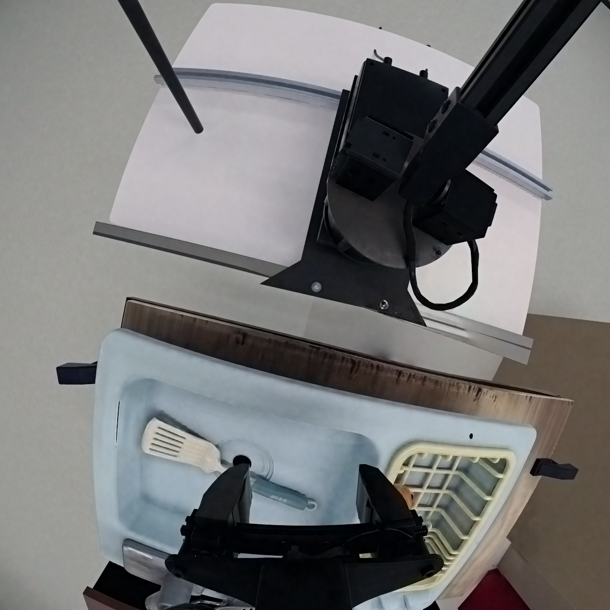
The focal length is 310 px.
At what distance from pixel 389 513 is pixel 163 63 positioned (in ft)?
1.082

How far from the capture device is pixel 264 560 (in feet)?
0.255

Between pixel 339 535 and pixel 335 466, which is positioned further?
pixel 335 466

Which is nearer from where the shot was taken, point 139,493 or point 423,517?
point 139,493

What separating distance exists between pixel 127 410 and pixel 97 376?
3.8 centimetres

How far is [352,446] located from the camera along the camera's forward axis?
256 millimetres

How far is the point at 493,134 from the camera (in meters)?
0.108

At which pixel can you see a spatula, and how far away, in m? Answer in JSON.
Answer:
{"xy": [201, 451], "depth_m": 0.257}

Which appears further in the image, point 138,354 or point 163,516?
point 163,516

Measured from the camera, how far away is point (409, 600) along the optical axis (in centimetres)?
21.0

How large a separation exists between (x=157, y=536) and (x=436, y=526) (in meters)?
0.302

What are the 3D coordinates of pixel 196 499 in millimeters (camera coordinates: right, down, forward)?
(-113, 203, 264)

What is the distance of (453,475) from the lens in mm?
270

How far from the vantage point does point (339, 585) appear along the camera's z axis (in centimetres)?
6.6

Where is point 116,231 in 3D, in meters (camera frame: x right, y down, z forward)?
(-0.210, -0.081, 0.292)

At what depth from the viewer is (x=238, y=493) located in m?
0.113

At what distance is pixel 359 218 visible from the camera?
19.7 centimetres

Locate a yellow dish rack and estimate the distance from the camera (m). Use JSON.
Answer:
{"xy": [483, 452], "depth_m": 0.207}

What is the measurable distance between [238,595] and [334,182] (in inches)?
9.03
